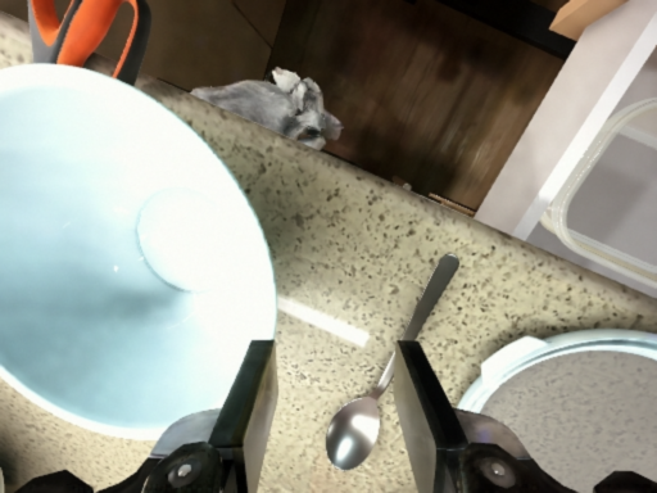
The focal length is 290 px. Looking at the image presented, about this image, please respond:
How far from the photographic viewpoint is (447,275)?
194 millimetres

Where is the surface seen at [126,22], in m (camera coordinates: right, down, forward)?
(-0.285, -0.316, 0.411)

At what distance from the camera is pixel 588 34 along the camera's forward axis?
0.250m

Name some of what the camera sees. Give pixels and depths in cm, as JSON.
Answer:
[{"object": "spoon", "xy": [363, 424], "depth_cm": 23.7}]

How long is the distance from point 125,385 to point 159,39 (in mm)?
536

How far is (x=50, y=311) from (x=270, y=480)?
0.233 m

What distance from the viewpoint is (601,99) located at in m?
0.201

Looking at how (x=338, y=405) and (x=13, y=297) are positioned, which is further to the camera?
(x=338, y=405)

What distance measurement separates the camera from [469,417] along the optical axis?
66mm

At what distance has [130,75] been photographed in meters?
0.180

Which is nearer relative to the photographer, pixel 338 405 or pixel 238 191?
pixel 238 191

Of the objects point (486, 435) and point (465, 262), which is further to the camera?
point (465, 262)

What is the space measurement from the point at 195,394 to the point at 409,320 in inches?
5.61

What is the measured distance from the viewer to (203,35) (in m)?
0.565

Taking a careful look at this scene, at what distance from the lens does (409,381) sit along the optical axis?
0.244ft

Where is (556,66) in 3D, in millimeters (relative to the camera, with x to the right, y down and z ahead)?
(671, -531, 857)

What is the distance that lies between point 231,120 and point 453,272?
0.584ft

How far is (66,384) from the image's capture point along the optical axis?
6.85 inches
